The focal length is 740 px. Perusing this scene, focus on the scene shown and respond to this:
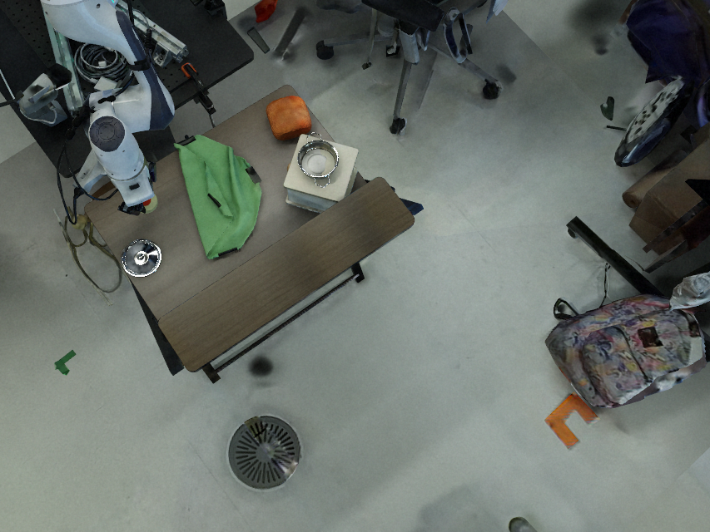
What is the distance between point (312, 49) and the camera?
2.843 metres

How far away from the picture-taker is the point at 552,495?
239.9 centimetres

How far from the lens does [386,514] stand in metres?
2.351

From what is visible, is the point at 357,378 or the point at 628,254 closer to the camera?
the point at 357,378

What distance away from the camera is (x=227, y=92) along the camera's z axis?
276.5cm

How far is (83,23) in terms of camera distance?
137.2cm

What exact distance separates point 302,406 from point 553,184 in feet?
4.003

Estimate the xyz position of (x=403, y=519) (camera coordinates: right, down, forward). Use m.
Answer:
(0.153, 0.807, 2.349)

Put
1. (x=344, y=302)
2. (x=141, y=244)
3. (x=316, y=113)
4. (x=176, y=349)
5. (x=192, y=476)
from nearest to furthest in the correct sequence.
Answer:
(x=176, y=349) → (x=141, y=244) → (x=192, y=476) → (x=344, y=302) → (x=316, y=113)

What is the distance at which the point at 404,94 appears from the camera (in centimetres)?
280.8

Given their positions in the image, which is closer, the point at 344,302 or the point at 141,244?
the point at 141,244

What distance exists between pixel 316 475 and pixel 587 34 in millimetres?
1987

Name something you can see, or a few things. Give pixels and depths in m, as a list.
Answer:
- green cloth [221, 183]: 1.887 m
- silver lid [133, 259]: 1.816 m
- silver pot [315, 167]: 1.796 m

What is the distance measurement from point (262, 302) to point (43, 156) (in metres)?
1.411

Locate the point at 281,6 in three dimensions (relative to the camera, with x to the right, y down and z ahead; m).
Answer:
(-0.287, -1.017, 2.893)

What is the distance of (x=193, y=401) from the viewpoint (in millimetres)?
2420

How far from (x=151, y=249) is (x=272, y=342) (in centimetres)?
76.4

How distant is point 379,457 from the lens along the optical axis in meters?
2.402
